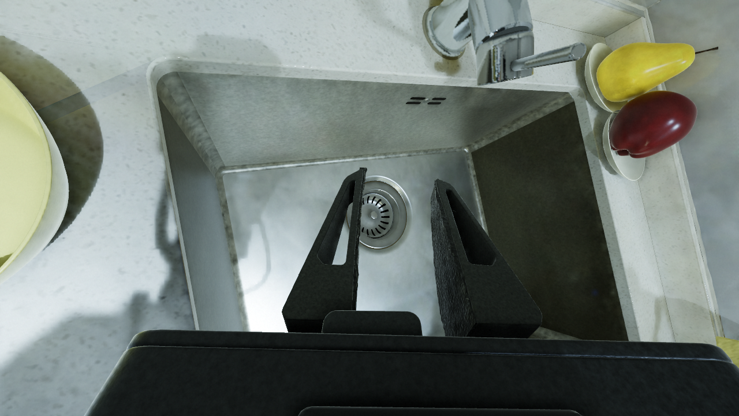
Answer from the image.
Query: Estimate the true distance between pixel (719, 217) and the dark red fruit seen at (635, 137). [cm] Leave out the unit.
Result: 16.7
Query: camera distance: the faucet seen at (502, 51) less than the yellow pear seen at (644, 70)? Reply YES or NO.
Result: YES
Query: Depth to pixel (719, 217), please. [cm] Leave out the unit.
Result: 37.5
Query: The drain basket seen at (370, 222): less than 20 cm from camera? Reply YES or NO.
Result: NO
Query: dist pixel (437, 318) to the yellow pear seen at (644, 70), in cm? Leave out the unit.
Result: 45.4
